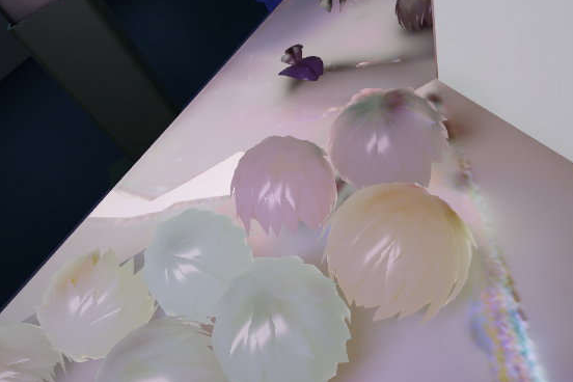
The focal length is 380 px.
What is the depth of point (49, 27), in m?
0.621
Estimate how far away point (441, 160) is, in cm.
21.7
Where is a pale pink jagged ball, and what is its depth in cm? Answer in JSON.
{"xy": [385, 134], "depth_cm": 20.0}
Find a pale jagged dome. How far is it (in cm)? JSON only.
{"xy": [261, 323], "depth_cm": 15.4}
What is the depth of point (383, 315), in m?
0.173
